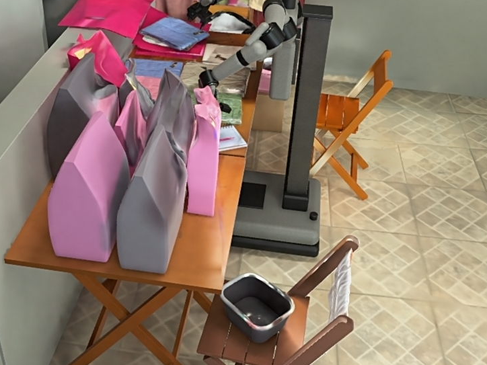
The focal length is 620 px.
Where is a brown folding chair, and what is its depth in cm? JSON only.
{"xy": [235, 349], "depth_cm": 204.6}
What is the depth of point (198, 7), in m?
3.090
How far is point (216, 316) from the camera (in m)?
2.156
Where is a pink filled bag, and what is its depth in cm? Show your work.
Pixel: (83, 231)
Edges: (73, 258), (106, 117)
Size in the image = √((106 - 73)² + (258 - 117)²) = 145 px
True size ≈ 45.6 cm
Distance = focal length · true size / size in the image = 620 · 45.6 / 145 = 195.0 cm
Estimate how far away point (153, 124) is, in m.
2.034
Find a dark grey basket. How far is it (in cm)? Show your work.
Pixel: (256, 318)
Edges: (227, 282), (282, 328)
Size in the image = √((282 - 227)² + (328 - 282)²) = 72 px
True size ≈ 24.0 cm
Distance = focal length · true size / size in the image = 620 · 24.0 / 72 = 206.7 cm
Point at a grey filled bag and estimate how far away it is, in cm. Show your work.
Pixel: (137, 228)
Edges: (133, 269), (171, 145)
Size in the image = √((171 - 133)² + (269 - 145)²) = 130 px
True size ≈ 40.1 cm
Distance = focal length · true size / size in the image = 620 · 40.1 / 130 = 191.2 cm
